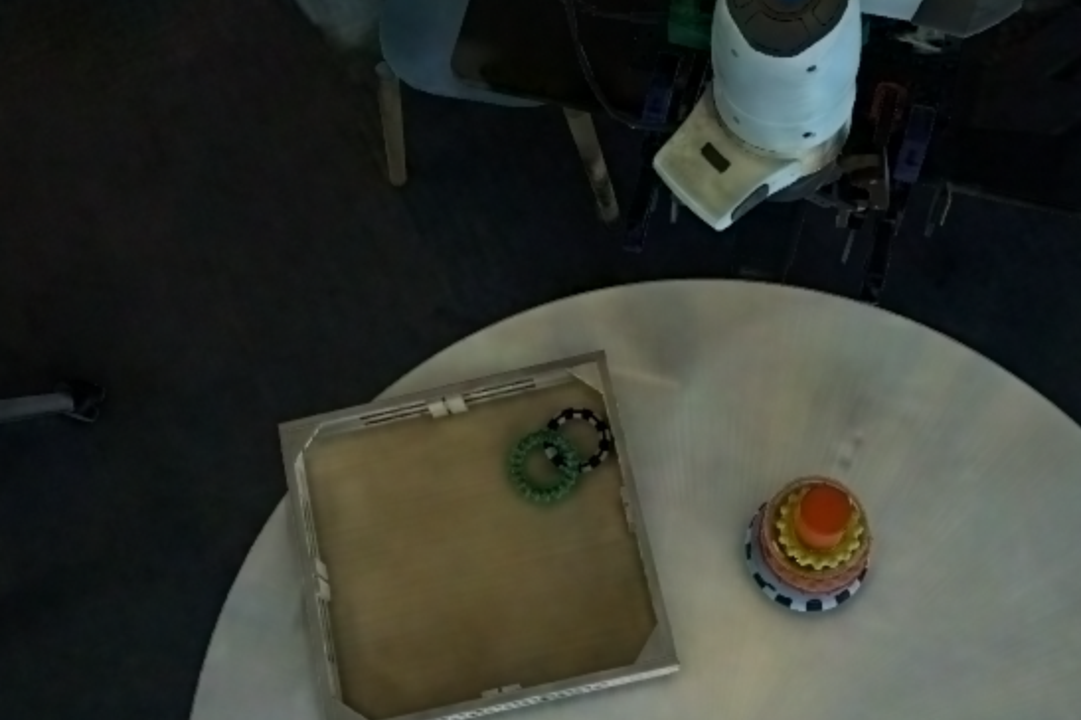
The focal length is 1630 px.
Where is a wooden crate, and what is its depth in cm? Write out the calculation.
Location: (417, 622)
Edges: (304, 585), (642, 510)
Size in pixels = √((642 − 304)² + (585 − 510)²) = 346 px
Physical size ≈ 30.0 cm
Depth = focal length × physical size / size in pixels = 1630 × 30.0 / 346 = 141.3 cm
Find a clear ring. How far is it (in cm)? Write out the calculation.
Location: (781, 495)
Edges: (778, 488), (853, 563)
Size in pixels = √((853 − 778)² + (563 − 488)²) = 106 px
Physical size ≈ 8.3 cm
Depth = focal length × physical size / size in pixels = 1630 × 8.3 / 106 = 127.6 cm
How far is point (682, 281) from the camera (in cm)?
152.9
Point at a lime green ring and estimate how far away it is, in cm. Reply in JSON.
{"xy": [797, 550], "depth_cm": 130.0}
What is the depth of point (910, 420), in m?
1.462
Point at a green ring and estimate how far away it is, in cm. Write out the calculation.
Location: (568, 483)
Edges: (543, 431), (543, 500)
Size in pixels = 500 − 431 = 69 px
Physical size ≈ 6.2 cm
Depth = focal length × physical size / size in pixels = 1630 × 6.2 / 69 = 146.5 cm
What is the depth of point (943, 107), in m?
1.531
